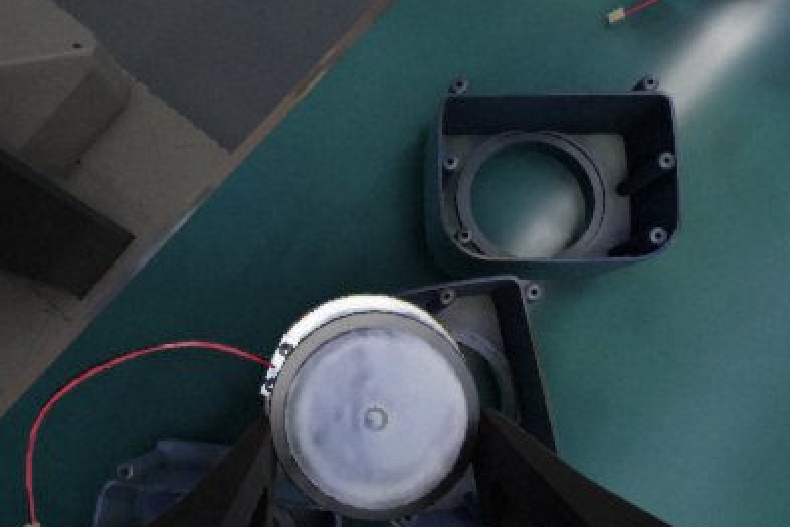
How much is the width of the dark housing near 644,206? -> 0.084 m
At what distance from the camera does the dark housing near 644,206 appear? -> 0.180 m
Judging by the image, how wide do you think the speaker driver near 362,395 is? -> 0.045 m
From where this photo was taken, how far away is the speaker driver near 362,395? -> 0.103 m
